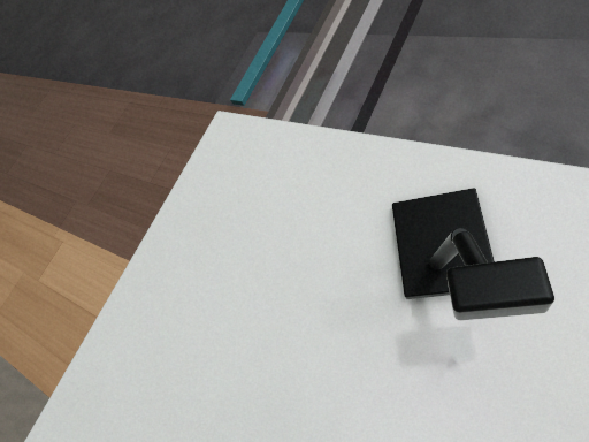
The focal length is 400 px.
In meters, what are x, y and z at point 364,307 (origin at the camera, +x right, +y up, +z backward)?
(0.071, -0.088, -0.409)

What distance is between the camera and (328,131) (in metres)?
0.526

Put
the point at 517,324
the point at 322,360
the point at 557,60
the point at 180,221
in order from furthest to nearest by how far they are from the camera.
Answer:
the point at 557,60, the point at 180,221, the point at 322,360, the point at 517,324

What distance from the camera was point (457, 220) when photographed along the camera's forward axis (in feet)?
1.317

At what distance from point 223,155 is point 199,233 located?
0.395 feet

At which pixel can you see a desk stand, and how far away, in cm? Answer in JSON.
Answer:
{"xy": [473, 282], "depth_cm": 25.4}

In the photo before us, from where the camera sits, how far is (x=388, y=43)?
1572 millimetres

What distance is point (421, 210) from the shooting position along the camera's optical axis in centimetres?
42.0

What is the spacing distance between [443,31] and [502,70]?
0.296m

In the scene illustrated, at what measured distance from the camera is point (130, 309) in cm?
51.8

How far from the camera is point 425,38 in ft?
4.967

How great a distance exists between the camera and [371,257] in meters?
0.430

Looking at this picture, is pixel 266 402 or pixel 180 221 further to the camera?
pixel 180 221

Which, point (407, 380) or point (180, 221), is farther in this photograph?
point (180, 221)

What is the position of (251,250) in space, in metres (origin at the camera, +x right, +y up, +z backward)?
(-0.052, -0.036, -0.490)

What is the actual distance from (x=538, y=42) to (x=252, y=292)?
138.9 centimetres

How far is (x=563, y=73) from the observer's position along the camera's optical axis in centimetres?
124.9

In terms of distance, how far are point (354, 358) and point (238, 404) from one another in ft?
0.426
